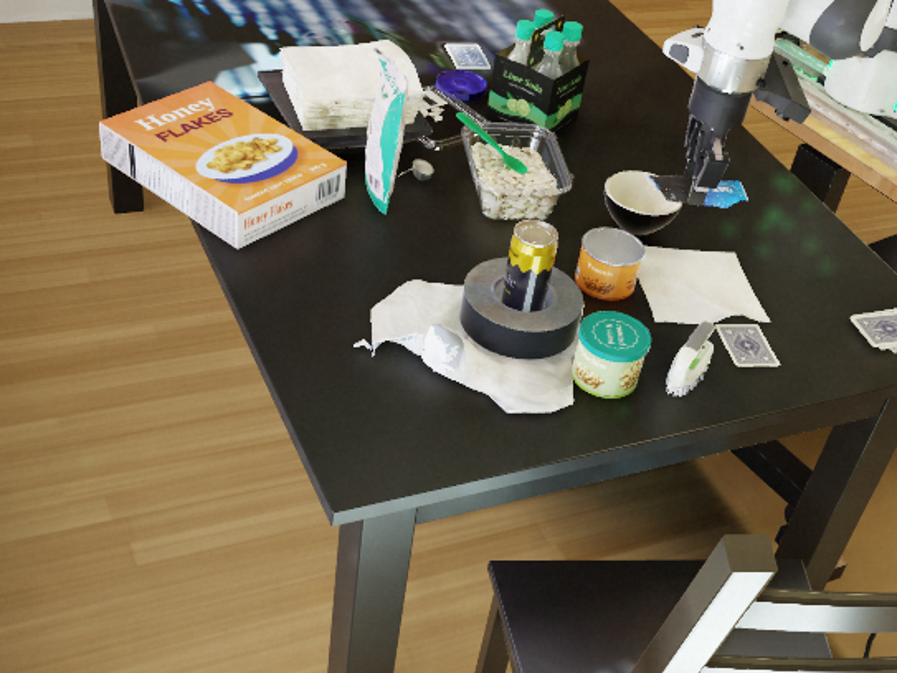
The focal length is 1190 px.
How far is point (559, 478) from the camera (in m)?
1.483
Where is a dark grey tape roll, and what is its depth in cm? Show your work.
Pixel: (565, 296)
Opposite edges: (460, 299), (579, 320)
Size in the image = √((579 - 460)² + (320 - 299)²) = 121 px
Real size ≈ 15.3 cm
Distance = focal length × real size / size in the image = 1190 × 15.3 / 121 = 150.5 cm
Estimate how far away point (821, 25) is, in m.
1.437
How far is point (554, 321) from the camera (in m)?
1.495
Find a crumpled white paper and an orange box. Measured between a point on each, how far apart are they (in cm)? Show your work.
Crumpled white paper: pixel (425, 333), depth ≈ 152.0 cm
Orange box: pixel (161, 146), depth ≈ 165.1 cm
Difference across the image ≈ 45.7 cm
Depth difference = 165.1 - 152.0 = 13.1 cm
Distance = √(difference across the image² + depth difference²) = √(45.7² + 13.1²) = 47.5 cm
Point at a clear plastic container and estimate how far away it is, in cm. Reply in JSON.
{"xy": [521, 134], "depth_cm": 182.6}
